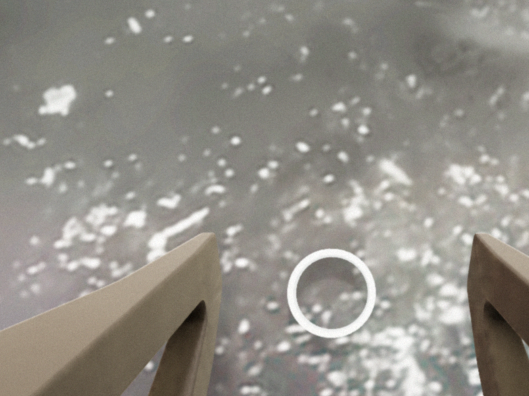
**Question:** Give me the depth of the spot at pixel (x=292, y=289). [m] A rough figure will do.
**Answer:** 0.14m

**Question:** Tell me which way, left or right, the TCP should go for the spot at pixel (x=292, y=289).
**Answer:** left

